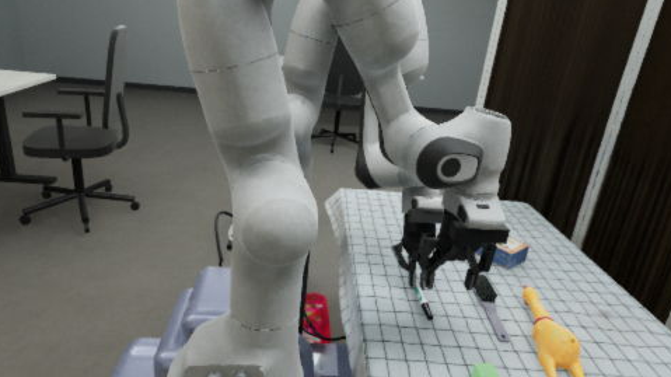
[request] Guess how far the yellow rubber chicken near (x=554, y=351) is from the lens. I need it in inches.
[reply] 33.8 in
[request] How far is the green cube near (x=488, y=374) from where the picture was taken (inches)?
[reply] 30.8 in
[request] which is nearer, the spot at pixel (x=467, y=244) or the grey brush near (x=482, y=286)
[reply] the spot at pixel (x=467, y=244)
